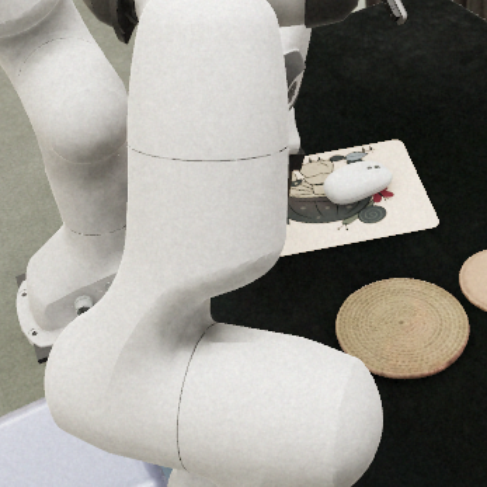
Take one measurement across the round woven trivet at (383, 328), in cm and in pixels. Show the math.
Actual size: about 16.0 cm
Opposite edges: (335, 328), (468, 328)
Apparent size = 468 - 335 = 133 px
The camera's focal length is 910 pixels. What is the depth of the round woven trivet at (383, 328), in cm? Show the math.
Depth = focal length * actual size / apparent size = 910 * 16.0 / 133 = 109.5 cm
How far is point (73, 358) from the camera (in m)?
0.66
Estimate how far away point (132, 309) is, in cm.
61.9
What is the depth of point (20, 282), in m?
1.29
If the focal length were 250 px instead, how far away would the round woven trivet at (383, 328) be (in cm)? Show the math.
Depth = focal length * actual size / apparent size = 250 * 16.0 / 133 = 30.1 cm
